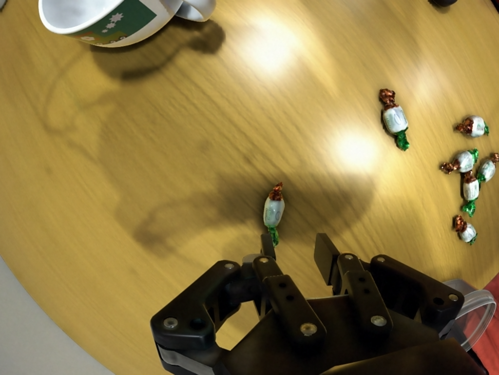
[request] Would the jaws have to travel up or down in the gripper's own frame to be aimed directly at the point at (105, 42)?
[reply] up
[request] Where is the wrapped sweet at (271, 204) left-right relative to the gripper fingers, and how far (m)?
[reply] left: 0.012 meters
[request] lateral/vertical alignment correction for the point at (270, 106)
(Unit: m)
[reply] left: 0.013 meters, up: 0.102 meters
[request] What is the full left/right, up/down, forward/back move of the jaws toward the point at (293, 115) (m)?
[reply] right: 0.007 meters, up: 0.094 meters, forward: 0.049 meters
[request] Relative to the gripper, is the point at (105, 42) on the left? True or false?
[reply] true
